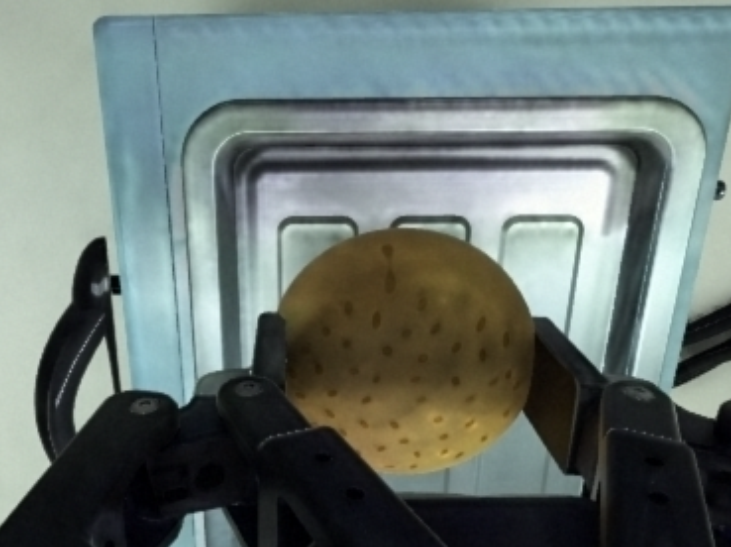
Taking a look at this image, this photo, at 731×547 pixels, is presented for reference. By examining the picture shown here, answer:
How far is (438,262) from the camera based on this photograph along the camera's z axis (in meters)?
0.149

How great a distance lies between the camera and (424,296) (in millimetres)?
147

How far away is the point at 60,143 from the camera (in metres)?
0.372

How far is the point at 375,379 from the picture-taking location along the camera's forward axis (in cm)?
15.1

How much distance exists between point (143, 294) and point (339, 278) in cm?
8.1

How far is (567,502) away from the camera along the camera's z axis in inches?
3.99

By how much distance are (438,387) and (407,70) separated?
0.089 metres

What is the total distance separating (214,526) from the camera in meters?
0.228

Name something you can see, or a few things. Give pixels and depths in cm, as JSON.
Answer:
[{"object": "light blue toaster oven", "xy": [690, 48], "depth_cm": 19.2}, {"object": "toy burger bun", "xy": [389, 337], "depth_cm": 14.8}]

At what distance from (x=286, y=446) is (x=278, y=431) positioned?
0.036 ft

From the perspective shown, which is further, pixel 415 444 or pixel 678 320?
pixel 678 320

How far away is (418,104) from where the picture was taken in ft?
0.615

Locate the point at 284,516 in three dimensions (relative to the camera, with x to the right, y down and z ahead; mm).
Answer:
(-12, 36, 98)

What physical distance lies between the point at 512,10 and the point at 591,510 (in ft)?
0.442

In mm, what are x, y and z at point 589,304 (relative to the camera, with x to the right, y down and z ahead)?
(71, 10, 225)

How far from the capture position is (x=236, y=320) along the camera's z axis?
8.38 inches

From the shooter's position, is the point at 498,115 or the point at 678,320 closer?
the point at 498,115

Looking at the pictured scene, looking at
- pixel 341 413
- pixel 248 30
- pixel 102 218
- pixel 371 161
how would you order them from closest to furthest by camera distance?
pixel 341 413, pixel 248 30, pixel 371 161, pixel 102 218
